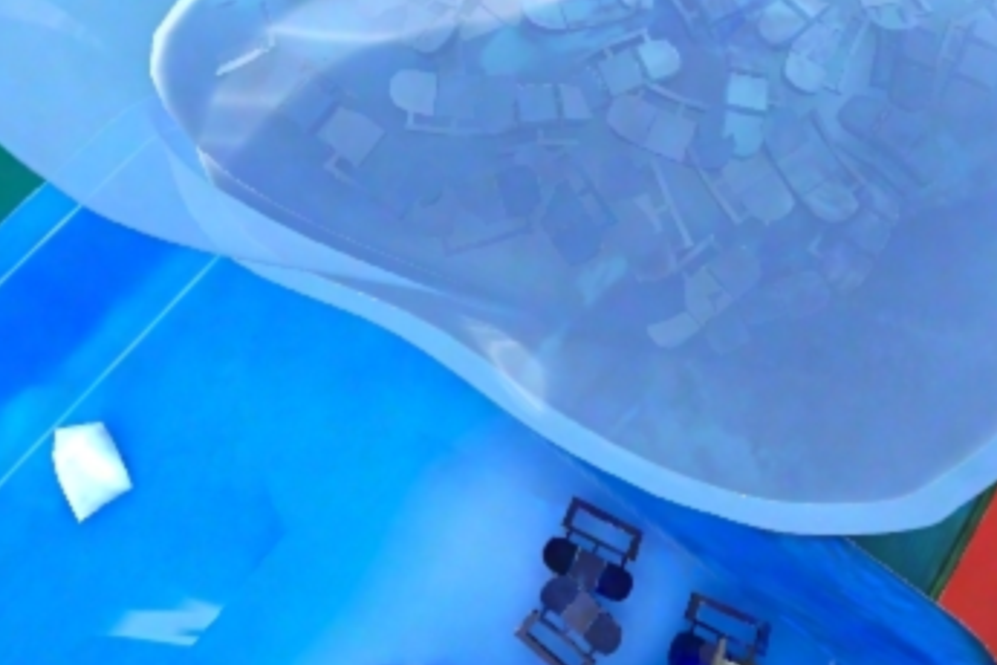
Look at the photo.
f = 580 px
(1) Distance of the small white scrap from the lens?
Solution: roughly 19.6 cm
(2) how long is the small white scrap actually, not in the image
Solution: roughly 2.9 cm
